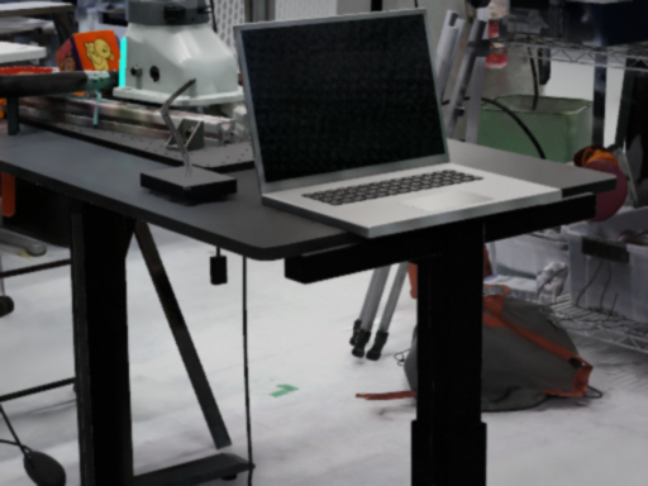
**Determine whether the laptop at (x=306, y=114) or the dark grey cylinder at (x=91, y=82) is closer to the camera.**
the laptop

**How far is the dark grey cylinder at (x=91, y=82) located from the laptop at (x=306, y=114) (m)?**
0.56 m

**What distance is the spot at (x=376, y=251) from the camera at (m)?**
1.81 m

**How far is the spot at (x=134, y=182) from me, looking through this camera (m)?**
2.05 m

